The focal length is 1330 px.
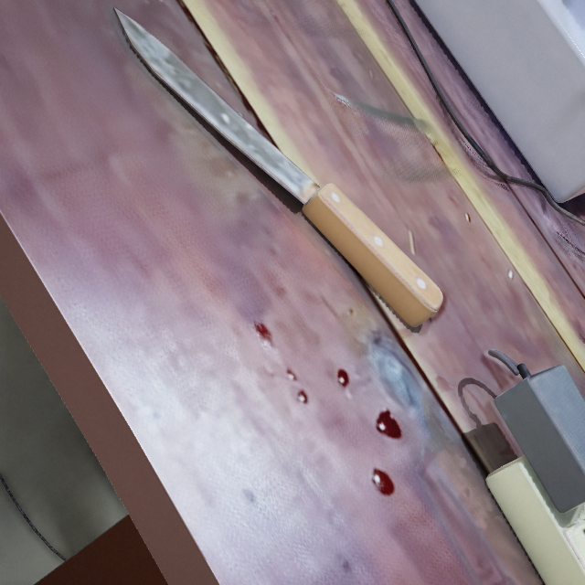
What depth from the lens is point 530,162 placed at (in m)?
0.955

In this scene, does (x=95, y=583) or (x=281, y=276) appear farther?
(x=95, y=583)

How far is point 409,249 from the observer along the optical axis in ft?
2.624

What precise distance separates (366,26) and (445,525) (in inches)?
15.09

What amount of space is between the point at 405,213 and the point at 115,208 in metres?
0.233

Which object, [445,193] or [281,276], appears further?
[445,193]

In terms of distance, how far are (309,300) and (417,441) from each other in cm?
9.4

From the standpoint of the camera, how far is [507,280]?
857 millimetres

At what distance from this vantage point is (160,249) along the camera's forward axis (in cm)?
65.0

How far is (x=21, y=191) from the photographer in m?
0.609

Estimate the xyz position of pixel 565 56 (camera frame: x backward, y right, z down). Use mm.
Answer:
(-922, 189, -164)

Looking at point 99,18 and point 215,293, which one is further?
point 99,18

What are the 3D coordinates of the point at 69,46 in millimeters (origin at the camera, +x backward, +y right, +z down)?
(-688, -116, -127)

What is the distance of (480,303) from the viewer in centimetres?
81.9

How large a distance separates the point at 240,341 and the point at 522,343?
0.242 m

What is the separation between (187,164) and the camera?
701 millimetres

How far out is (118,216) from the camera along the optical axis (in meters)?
0.643
